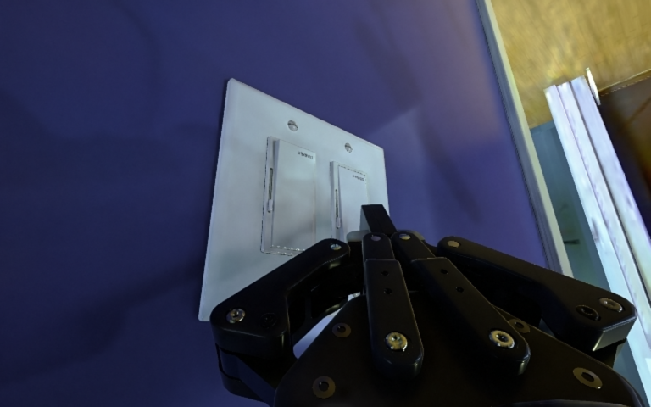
(1) Estimate the camera's range to the light switch @ column 292, row 225. I need it in cm.
Solution: ~15.7 cm
(2) Estimate the distance between the camera and the surface at column 318, row 13. I need it in cm.
Solution: ~24.1 cm
(3) How far away from the viewer does the surface at column 284, row 328 sit? I need it in cm.
Solution: ~7.9 cm
(4) Is the camera closer to the surface at column 393, row 146 than to the surface at column 440, row 259? True or false?
Solution: false
(5) i need the depth for the surface at column 66, row 139
I need it in cm.
Solution: ~11.3 cm
(6) Could you check if the surface at column 146, row 143 is closer to the camera than 6 cm? True or false?
Solution: false
(7) Find the real distance, not the image one, between the surface at column 146, row 143 and the light switch @ column 292, row 225. I need it in cm.
Solution: ~7.7 cm
